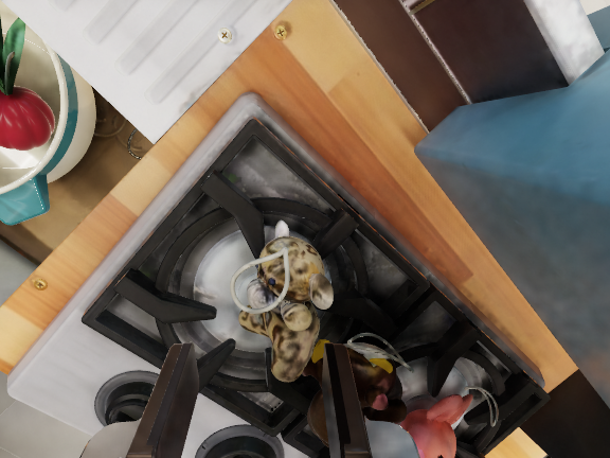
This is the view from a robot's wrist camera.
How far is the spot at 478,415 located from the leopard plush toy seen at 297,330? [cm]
17cm
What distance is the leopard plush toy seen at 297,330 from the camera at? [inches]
6in
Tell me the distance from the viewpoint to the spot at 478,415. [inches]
9in
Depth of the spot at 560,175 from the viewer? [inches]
3in
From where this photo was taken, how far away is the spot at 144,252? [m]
0.16m
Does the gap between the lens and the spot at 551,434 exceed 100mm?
yes
